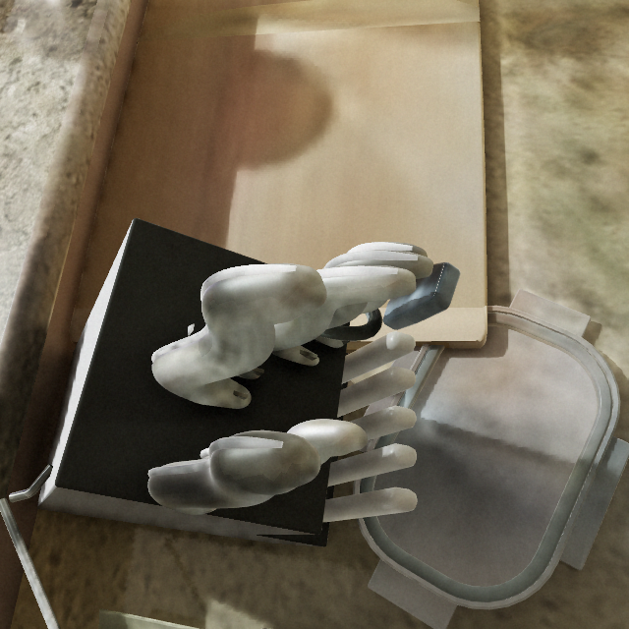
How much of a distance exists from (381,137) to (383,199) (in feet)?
0.204

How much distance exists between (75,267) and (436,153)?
1.035ft

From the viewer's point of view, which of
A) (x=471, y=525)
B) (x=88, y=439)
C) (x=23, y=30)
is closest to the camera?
(x=88, y=439)

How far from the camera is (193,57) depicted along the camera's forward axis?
0.625 m

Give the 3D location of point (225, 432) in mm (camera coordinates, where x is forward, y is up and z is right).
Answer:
(297, -55, -41)

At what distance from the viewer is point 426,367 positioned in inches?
18.17

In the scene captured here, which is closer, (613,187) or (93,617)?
(93,617)

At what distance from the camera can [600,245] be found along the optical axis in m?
0.485

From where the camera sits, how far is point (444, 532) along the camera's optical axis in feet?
1.383

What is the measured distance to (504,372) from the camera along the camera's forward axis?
0.457m

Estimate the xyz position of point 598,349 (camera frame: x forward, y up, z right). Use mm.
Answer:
(454, -25, 200)

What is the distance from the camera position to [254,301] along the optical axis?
0.578 feet

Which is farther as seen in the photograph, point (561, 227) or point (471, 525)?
point (561, 227)

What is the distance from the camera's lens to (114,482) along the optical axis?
270 mm

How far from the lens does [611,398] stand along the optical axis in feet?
1.411

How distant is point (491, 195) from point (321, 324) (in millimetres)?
340

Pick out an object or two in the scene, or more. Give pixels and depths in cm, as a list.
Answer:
- knife handle (350, 468): 35.6 cm

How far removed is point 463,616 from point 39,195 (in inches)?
15.87
